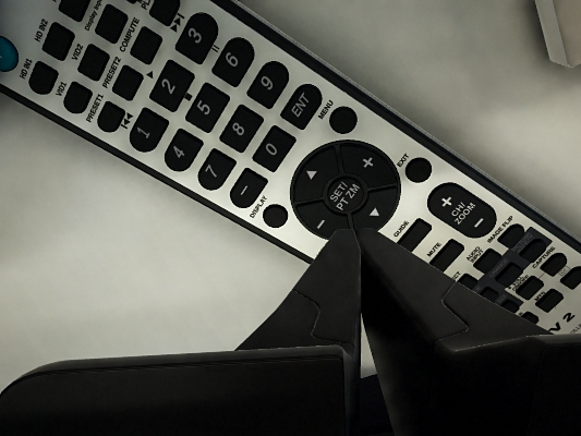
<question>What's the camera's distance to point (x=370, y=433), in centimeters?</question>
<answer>roughly 119.4 centimeters</answer>
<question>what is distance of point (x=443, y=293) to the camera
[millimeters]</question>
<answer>roughly 73 millimeters</answer>
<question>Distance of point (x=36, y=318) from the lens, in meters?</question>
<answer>roughly 0.182 meters</answer>
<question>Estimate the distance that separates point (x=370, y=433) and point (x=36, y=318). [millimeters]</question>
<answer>roughly 1163 millimeters</answer>
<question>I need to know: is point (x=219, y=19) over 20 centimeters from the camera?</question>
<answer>nope</answer>
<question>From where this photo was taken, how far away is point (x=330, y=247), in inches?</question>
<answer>roughly 3.8 inches</answer>
